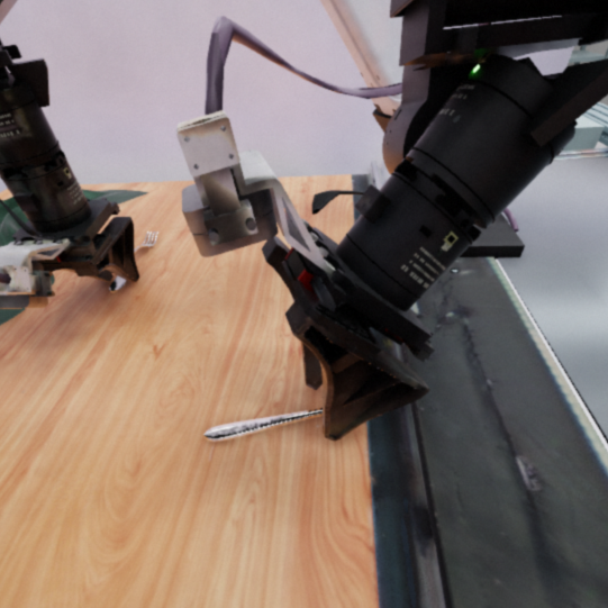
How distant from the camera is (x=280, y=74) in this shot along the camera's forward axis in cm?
77.8

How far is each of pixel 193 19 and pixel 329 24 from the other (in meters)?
0.227

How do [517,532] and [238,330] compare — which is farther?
[238,330]

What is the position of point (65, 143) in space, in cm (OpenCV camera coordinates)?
(-50.7, -30.4, 85.2)

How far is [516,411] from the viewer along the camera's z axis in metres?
0.278

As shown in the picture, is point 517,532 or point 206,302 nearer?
point 517,532

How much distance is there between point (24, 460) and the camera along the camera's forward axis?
0.254 metres

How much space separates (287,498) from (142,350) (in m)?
0.222

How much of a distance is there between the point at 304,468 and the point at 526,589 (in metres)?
0.147

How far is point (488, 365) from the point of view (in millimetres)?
322

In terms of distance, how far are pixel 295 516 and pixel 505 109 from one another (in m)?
0.237

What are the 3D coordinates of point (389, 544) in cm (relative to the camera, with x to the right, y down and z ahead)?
(5.4, 15.8, 20.8)

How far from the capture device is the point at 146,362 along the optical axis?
0.347m

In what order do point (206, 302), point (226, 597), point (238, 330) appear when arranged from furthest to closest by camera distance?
point (206, 302) → point (238, 330) → point (226, 597)

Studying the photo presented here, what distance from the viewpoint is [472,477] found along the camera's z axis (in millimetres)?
235

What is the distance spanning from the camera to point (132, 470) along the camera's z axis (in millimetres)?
245

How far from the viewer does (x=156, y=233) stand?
0.576 meters

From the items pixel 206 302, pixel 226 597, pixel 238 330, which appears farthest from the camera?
pixel 206 302

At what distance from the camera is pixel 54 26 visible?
0.757 meters

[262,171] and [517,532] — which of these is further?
[517,532]

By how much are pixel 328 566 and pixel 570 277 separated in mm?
411

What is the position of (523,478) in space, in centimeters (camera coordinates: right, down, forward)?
(14.5, 12.2, 23.1)

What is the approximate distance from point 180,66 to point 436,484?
820 mm
